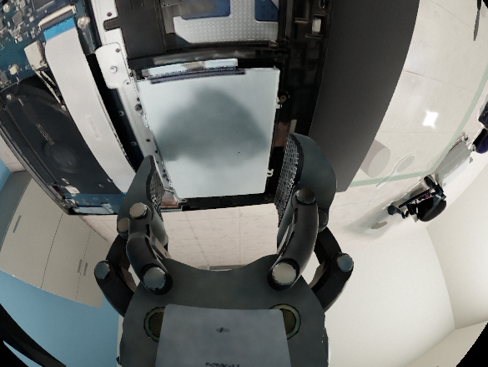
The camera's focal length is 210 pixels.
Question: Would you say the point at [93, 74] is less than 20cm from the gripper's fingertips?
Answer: yes

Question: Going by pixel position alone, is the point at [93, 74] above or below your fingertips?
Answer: above

